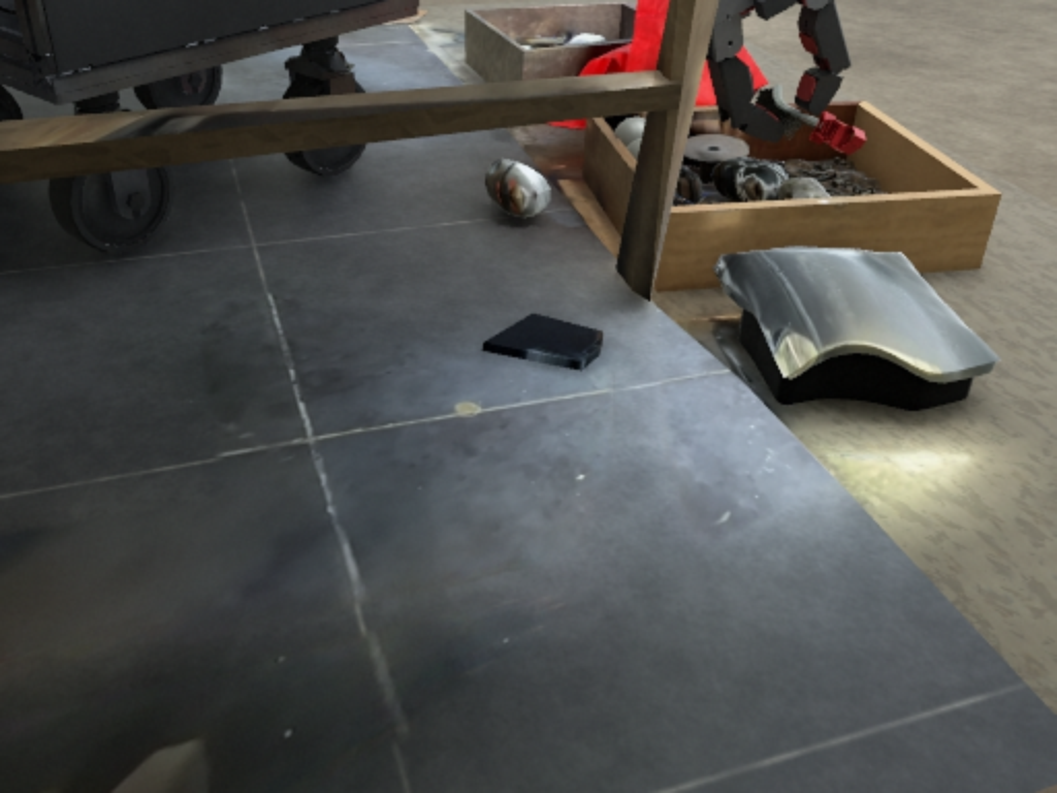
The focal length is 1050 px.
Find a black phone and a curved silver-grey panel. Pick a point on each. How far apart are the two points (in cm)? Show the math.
Black phone: pixel (556, 341), depth ≈ 107.9 cm
Curved silver-grey panel: pixel (899, 333), depth ≈ 102.3 cm
Gap across the image ≈ 33.2 cm
Depth gap = 107.9 - 102.3 = 5.6 cm
Straight-line distance = sqrt(gap across the image^2 + depth gap^2) = sqrt(33.2^2 + 5.6^2) = 33.7 cm
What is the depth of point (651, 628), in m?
0.757
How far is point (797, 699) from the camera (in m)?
0.706
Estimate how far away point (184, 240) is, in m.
1.275
